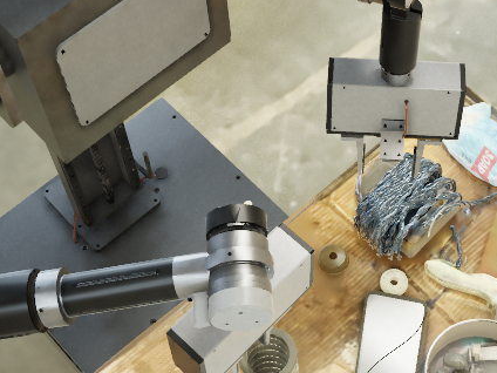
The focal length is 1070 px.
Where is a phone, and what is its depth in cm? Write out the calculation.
Location: (388, 344)
Opposite edges: (361, 331), (421, 339)
Span in pixels = sqrt((421 - 361)^2 + (339 - 331)^2) = 61 px
Real span: about 7.8 cm
Depth = focal length * real span / span in pixels = 1070 * 7.8 / 61 = 136.8 cm
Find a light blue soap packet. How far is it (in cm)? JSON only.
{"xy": [483, 140], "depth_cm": 147.8}
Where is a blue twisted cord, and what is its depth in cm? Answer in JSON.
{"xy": [395, 210], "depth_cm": 139.1}
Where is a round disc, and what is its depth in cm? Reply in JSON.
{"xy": [324, 257], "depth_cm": 143.3}
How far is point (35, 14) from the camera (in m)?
1.219
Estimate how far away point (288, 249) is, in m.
1.012
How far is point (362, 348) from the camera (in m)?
1.365
